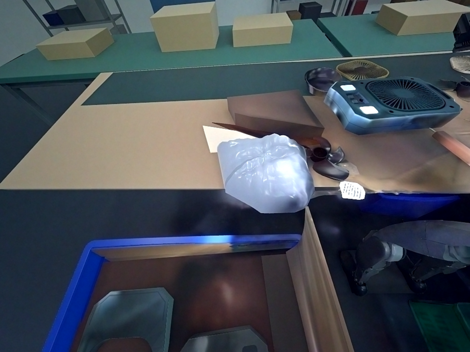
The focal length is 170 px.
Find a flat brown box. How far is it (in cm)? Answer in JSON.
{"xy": [277, 109], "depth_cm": 46.6}
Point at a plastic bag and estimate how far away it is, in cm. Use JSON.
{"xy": [280, 162], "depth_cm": 32.0}
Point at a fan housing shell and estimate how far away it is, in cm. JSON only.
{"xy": [148, 305], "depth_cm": 42.4}
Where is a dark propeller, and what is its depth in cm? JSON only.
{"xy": [342, 173], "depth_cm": 36.8}
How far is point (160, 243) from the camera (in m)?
0.468
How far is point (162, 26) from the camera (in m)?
0.834
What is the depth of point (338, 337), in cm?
20.9
